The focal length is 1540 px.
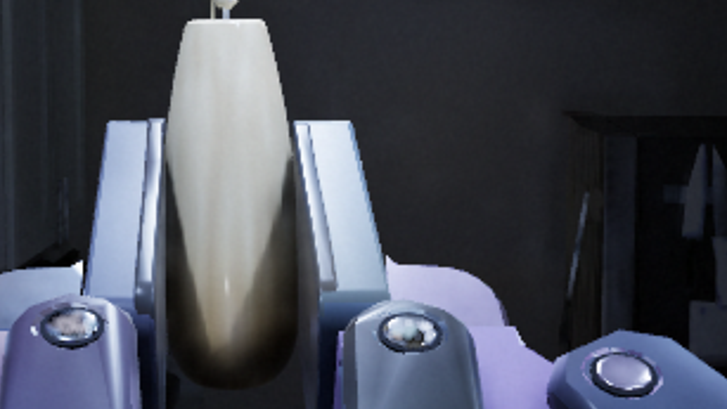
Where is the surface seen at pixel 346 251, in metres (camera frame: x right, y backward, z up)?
(-0.002, -0.155, -0.005)

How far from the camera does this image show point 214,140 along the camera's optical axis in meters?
0.166

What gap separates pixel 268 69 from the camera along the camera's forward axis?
0.556 feet

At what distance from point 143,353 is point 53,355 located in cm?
1.5

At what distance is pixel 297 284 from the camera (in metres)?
0.172

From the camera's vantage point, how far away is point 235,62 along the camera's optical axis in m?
0.167

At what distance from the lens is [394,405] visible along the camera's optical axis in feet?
0.432

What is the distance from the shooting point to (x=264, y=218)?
168 mm

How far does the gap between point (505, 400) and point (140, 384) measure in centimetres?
3.5

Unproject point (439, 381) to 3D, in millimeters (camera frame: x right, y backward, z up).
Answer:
(6, -135, -15)

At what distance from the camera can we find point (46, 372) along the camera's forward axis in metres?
0.132

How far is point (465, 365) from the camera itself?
13.7 cm

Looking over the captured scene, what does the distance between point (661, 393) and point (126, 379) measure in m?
0.046

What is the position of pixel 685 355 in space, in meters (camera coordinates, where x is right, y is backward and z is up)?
(0.028, -0.139, -0.013)

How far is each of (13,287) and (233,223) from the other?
2.7cm

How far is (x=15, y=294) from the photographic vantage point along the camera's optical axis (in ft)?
0.491
